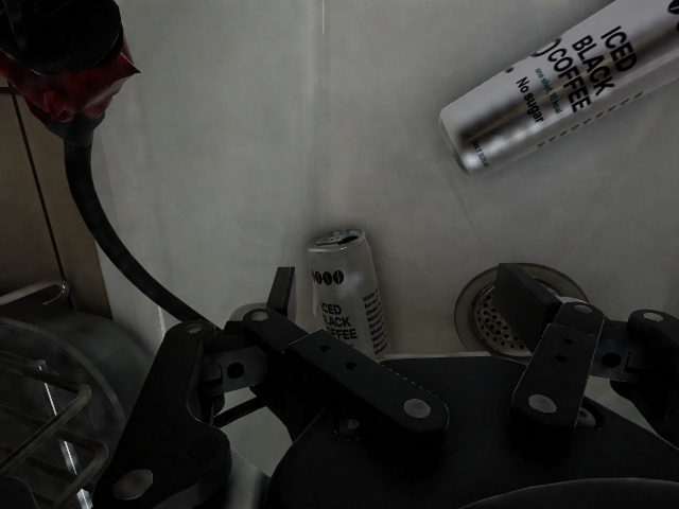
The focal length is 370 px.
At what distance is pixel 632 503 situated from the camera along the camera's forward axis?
36 millimetres

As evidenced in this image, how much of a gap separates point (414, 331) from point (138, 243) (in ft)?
0.901

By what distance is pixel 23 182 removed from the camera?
0.608ft

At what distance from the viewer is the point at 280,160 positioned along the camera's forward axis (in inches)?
11.35

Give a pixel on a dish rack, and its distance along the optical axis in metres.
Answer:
(9, 493), 0.105 metres

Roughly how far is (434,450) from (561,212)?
0.280m

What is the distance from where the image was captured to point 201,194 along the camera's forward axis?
0.208 m

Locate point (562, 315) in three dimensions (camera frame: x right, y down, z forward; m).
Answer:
(0.069, 0.019, 0.113)

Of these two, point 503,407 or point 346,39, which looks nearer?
point 503,407

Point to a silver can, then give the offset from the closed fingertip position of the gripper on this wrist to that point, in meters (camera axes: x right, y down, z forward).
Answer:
(497,120), offset (0.076, -0.094, 0.057)

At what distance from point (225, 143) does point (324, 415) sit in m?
0.185

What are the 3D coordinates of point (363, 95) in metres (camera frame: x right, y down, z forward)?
(0.020, -0.130, 0.303)

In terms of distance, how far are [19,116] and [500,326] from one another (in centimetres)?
38.0

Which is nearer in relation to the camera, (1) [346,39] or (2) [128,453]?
(2) [128,453]

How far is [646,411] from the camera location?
10.9 centimetres

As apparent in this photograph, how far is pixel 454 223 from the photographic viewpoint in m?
0.322

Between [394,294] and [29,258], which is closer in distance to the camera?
[29,258]

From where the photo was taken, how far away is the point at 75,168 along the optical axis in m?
0.091

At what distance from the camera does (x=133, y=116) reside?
0.156m
